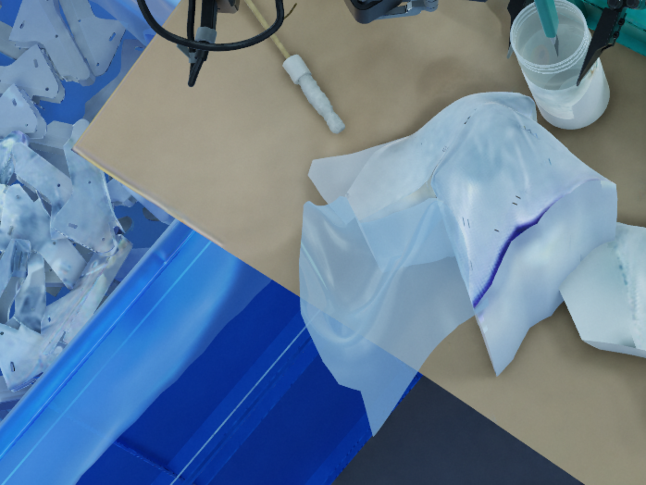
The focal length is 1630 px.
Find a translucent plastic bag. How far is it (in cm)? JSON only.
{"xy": [361, 304], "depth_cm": 124.2}
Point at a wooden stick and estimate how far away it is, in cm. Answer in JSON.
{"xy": [319, 98], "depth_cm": 136.1}
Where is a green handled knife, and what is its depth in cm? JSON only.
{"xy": [551, 21], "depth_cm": 115.2}
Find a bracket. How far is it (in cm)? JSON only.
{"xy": [5, 273], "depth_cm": 174.3}
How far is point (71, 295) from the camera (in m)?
1.736
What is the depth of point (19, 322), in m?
1.732
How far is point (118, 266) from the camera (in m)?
1.736
